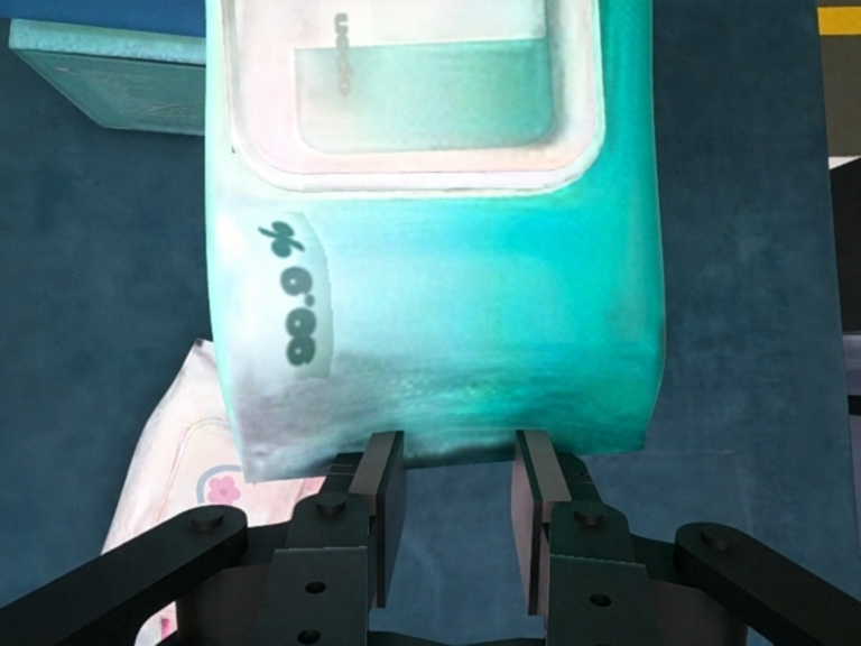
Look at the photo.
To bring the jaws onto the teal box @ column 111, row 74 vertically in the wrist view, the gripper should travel 10.5 cm up.
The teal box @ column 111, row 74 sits 29.7 cm from the camera.
